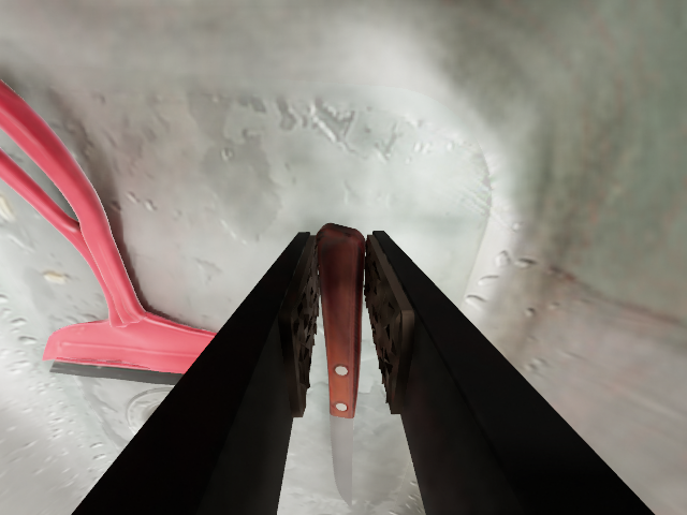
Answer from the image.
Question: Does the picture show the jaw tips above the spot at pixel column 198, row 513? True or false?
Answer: True.

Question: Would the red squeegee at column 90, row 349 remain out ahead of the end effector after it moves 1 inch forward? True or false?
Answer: true

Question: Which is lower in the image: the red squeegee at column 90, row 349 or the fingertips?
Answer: The red squeegee at column 90, row 349 is lower in the image.

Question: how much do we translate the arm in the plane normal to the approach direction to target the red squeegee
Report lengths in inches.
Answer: Correction is 6.5 inches to the left and 3.1 inches down.

